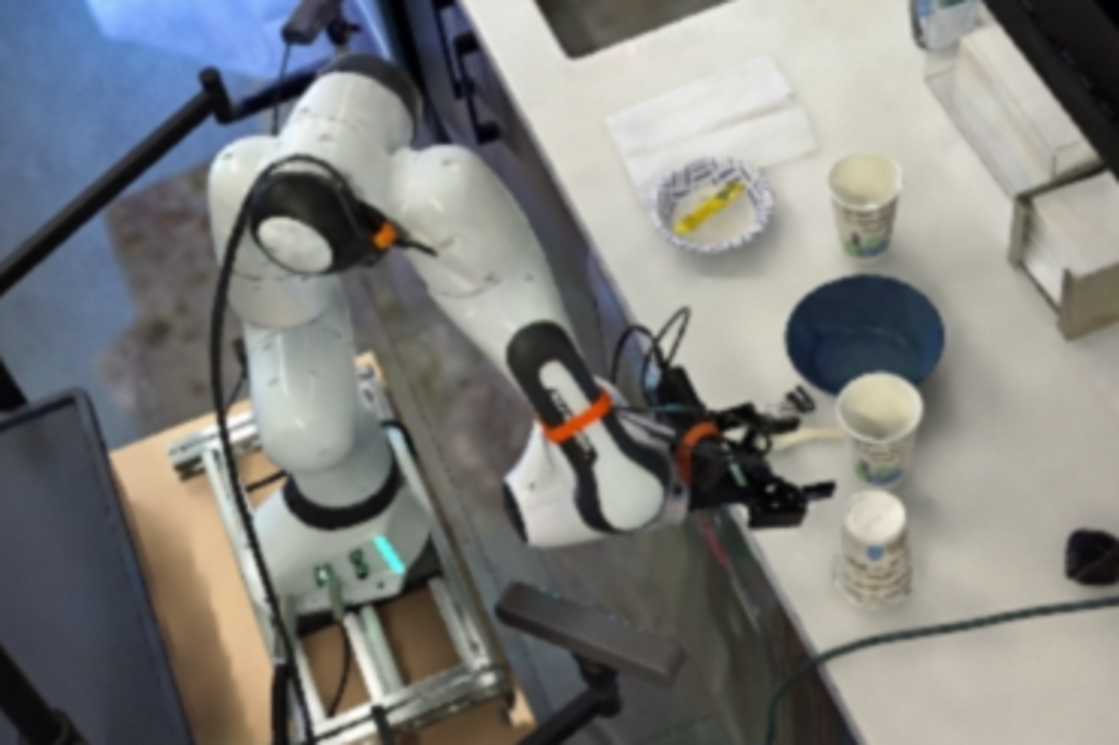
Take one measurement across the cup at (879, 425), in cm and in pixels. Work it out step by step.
True size ≈ 12.6 cm
Opposite edges: (879, 374), (879, 487)
Size in pixels = 487 − 374 = 113 px
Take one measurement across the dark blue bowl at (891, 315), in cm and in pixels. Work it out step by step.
True size ≈ 17.5 cm
Opposite edges: (787, 352), (940, 317)
Size in pixels = √((940 − 787)² + (352 − 317)²) = 157 px
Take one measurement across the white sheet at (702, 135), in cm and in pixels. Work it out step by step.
True size ≈ 23.0 cm
Opposite edges: (627, 165), (792, 100)
Size in pixels = √((792 − 627)² + (165 − 100)²) = 177 px
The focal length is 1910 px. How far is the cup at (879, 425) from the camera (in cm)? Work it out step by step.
Distance from the camera = focal length × true size / size in pixels = 1910 × 12.6 / 113 = 213.0 cm
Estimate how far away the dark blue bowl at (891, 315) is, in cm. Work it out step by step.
Distance from the camera = focal length × true size / size in pixels = 1910 × 17.5 / 157 = 212.9 cm
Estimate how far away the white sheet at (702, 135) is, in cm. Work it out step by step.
Distance from the camera = focal length × true size / size in pixels = 1910 × 23.0 / 177 = 248.2 cm
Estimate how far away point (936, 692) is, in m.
1.939
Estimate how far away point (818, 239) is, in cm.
229.7
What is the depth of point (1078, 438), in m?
2.085
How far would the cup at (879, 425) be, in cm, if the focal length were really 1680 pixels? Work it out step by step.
Distance from the camera = focal length × true size / size in pixels = 1680 × 12.6 / 113 = 187.3 cm
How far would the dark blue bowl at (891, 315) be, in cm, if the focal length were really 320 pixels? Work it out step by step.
Distance from the camera = focal length × true size / size in pixels = 320 × 17.5 / 157 = 35.7 cm
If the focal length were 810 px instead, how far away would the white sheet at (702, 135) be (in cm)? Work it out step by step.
Distance from the camera = focal length × true size / size in pixels = 810 × 23.0 / 177 = 105.3 cm
